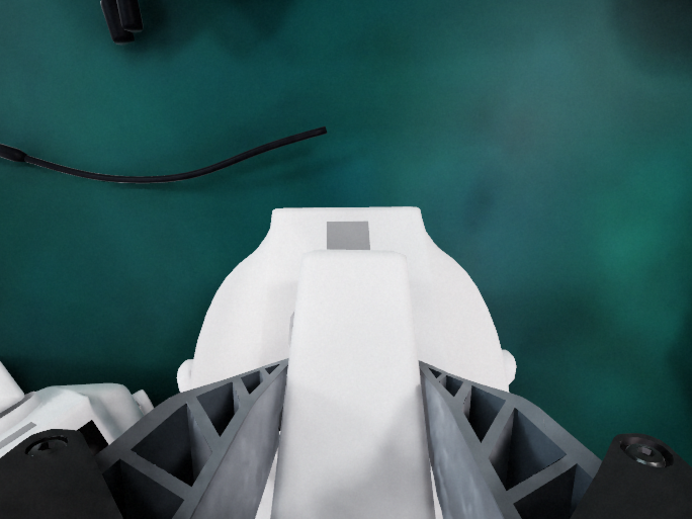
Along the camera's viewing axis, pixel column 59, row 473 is 2.0 inches out.
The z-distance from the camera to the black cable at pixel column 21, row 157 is 11.2 inches.
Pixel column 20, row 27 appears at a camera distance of 11.2 inches.
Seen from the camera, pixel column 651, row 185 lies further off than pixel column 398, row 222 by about 4.2 inches.
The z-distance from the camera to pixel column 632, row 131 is 10.8 inches.
